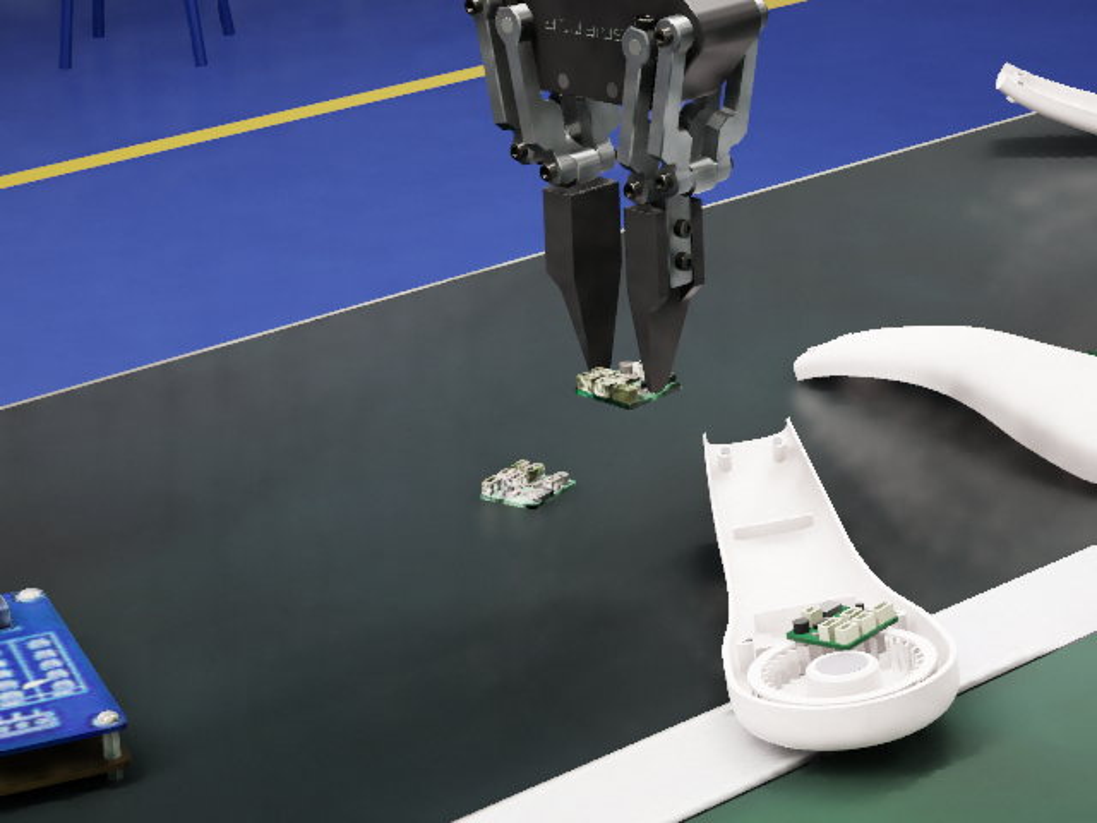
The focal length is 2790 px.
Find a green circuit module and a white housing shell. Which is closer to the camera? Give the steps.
Green circuit module: at (851, 628), depth ≈ 77.3 cm
White housing shell: at (1073, 110), depth ≈ 129.6 cm
Depths: 77.3 < 129.6
Closer to the camera: green circuit module
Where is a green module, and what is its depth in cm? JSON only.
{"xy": [609, 391], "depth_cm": 83.7}
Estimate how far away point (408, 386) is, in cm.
104.6
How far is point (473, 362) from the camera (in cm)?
106.8
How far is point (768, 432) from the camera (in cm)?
98.6
